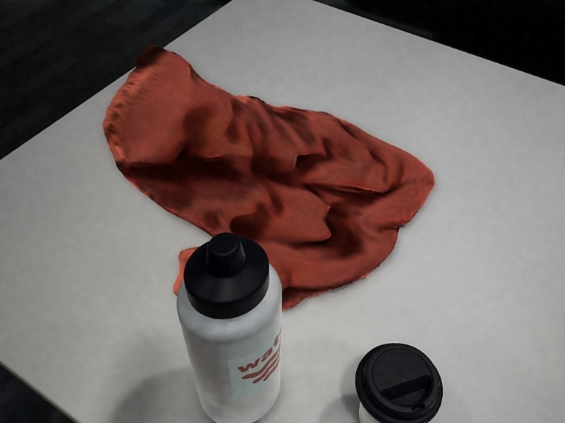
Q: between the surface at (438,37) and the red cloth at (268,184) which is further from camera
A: surface at (438,37)
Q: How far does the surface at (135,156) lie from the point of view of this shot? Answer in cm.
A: 78.9
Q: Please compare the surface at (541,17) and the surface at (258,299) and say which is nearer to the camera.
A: surface at (258,299)
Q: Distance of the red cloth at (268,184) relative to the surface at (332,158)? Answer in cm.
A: 11.3
